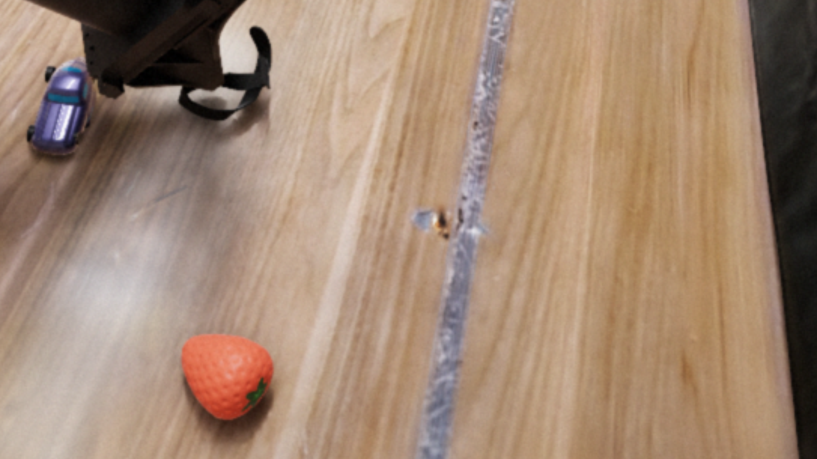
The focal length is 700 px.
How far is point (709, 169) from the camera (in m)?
0.594
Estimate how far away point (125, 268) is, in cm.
41.0
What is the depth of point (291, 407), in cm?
39.9
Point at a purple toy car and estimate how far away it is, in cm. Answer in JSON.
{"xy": [56, 115], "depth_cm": 43.0}
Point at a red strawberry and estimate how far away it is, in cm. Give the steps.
Location: (217, 361)
Edges: (186, 376), (271, 376)
Apparent size = 271 - 186 = 85 px
Real size ≈ 4.4 cm
Depth = focal length × real size / apparent size = 700 × 4.4 / 85 = 36.2 cm
